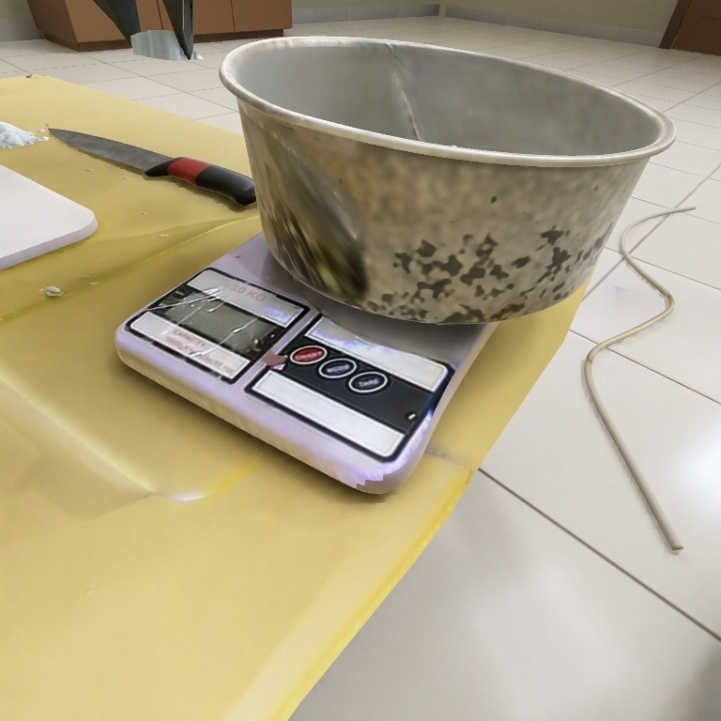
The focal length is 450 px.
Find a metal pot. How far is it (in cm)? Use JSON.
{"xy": [371, 121], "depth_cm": 29.9}
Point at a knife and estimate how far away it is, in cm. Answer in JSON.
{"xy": [168, 167], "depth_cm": 38.8}
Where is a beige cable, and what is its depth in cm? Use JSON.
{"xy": [663, 521], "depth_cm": 42.3}
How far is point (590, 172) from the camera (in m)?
0.151
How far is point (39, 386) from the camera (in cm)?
20.7
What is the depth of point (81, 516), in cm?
16.2
